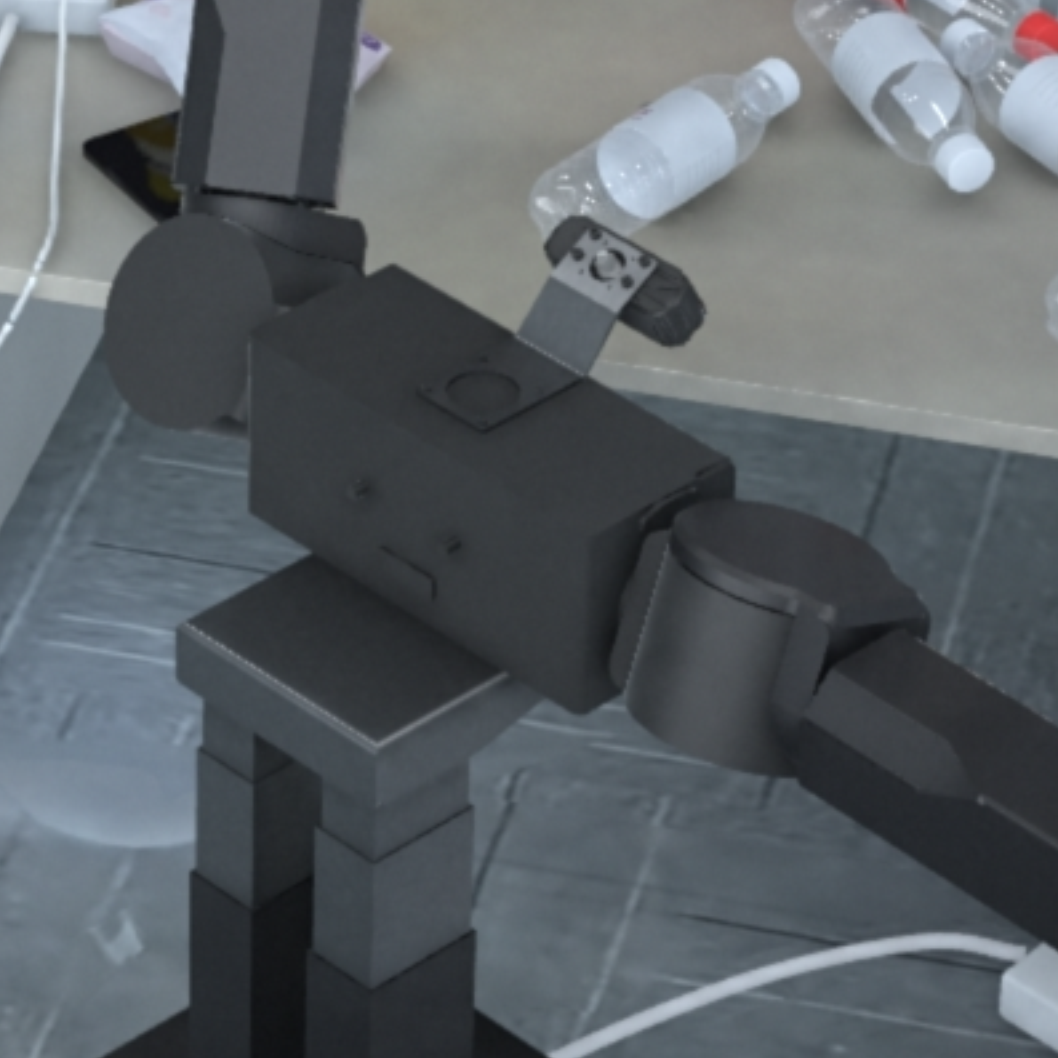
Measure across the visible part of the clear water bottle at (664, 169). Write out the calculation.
Actual size ≈ 5.8 cm
Edges: (631, 116), (684, 200)
Size in pixels = √((684 − 631)² + (200 − 116)²) = 99 px
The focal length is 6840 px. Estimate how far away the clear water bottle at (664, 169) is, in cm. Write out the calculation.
Depth = focal length × actual size / size in pixels = 6840 × 5.8 / 99 = 400.7 cm
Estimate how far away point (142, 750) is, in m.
4.839
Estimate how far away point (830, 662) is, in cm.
348.0
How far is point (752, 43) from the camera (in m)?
4.198
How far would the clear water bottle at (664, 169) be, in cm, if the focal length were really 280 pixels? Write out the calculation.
Depth = focal length × actual size / size in pixels = 280 × 5.8 / 99 = 16.4 cm
